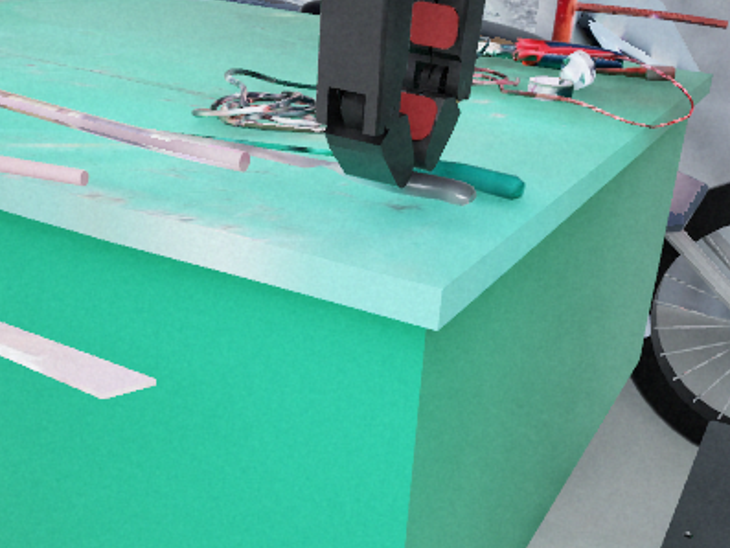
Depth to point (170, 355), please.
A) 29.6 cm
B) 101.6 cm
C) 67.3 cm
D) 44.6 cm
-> C
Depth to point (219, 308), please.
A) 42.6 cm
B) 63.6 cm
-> B
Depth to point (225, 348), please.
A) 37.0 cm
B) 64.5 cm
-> B
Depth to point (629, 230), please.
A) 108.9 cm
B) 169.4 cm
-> A
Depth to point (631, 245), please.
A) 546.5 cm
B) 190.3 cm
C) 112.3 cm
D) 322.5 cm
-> C
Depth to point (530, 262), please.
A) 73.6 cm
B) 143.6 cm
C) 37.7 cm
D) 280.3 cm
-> A
